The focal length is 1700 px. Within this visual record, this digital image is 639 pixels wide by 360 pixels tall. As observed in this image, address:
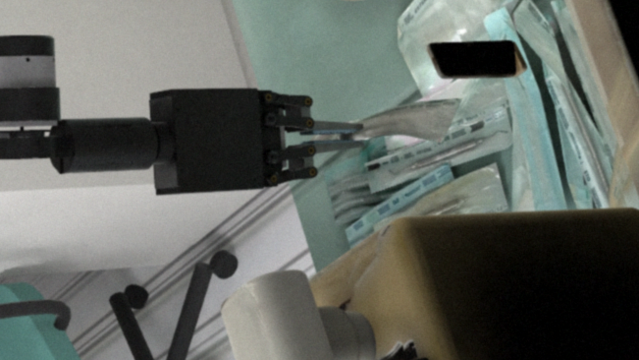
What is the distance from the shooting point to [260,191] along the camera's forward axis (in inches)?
135.45

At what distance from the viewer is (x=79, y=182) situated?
3.064 m

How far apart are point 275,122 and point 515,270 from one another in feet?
1.248

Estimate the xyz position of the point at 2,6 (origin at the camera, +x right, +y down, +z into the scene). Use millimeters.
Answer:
(-588, -322, 3137)

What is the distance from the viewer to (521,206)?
62.58 inches

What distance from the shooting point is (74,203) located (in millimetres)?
3122

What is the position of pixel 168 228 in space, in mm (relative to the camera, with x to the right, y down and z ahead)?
(-306, 98, 3424)

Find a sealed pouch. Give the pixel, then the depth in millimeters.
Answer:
(346,201), 1812 millimeters

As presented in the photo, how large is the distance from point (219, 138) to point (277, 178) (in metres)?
0.074

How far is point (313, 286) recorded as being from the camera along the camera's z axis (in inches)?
50.98

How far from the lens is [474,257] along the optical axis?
124.0cm

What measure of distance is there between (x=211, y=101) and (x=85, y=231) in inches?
71.33

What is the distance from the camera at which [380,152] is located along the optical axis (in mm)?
1766

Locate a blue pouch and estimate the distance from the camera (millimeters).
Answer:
[399, 201], 1738 millimeters

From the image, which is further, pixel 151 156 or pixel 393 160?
pixel 393 160

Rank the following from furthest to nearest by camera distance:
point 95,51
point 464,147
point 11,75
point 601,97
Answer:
1. point 95,51
2. point 464,147
3. point 601,97
4. point 11,75

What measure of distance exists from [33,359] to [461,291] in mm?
2132

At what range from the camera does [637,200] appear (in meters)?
1.470

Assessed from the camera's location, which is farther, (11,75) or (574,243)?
(11,75)
